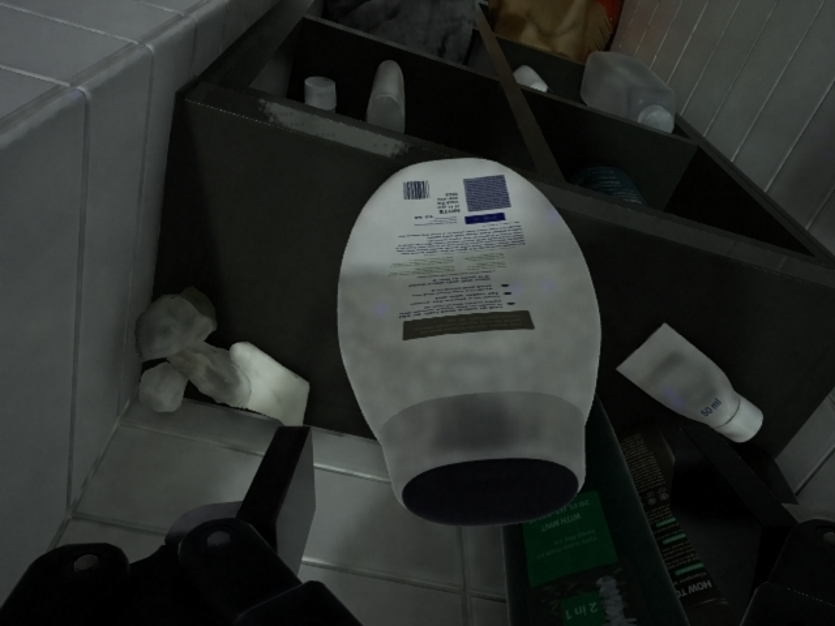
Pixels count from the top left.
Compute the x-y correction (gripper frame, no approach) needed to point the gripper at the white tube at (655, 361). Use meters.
0.137 m right and 0.086 m down
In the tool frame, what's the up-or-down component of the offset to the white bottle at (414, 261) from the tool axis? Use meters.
0.008 m up
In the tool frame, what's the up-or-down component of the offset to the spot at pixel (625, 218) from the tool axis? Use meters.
0.007 m up
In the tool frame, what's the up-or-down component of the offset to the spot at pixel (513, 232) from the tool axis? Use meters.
0.017 m up
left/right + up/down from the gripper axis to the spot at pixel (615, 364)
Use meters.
0.113 m right and 0.091 m down
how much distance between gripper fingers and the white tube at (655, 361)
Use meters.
0.311 m
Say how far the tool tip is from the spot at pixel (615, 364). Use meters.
0.310 m
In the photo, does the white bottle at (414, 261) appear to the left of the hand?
Yes
